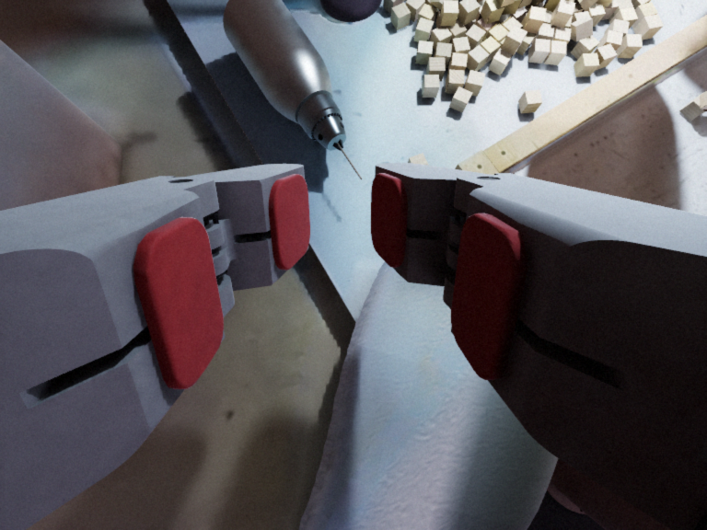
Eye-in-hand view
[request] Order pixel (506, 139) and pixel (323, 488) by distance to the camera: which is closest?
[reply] pixel (323, 488)
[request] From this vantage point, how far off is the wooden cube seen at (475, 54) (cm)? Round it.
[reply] 22 cm
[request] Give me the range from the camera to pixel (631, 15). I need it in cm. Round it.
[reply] 23 cm
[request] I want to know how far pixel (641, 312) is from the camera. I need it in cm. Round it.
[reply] 4 cm
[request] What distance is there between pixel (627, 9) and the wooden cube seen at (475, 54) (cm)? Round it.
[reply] 11 cm
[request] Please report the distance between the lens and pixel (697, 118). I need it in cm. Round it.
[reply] 22 cm
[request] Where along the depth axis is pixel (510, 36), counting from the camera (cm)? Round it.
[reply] 21 cm
